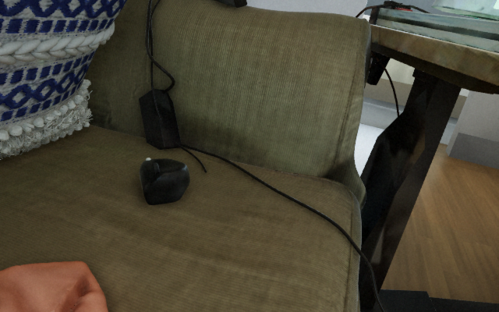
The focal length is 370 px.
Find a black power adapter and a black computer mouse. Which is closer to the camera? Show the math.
Black power adapter: at (168, 131), depth ≈ 68.0 cm
Black computer mouse: at (168, 171), depth ≈ 50.0 cm
Compare the depths: 50.0 < 68.0
Closer to the camera: black computer mouse
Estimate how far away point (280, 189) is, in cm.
57.7
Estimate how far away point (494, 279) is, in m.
1.263
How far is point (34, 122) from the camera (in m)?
0.543
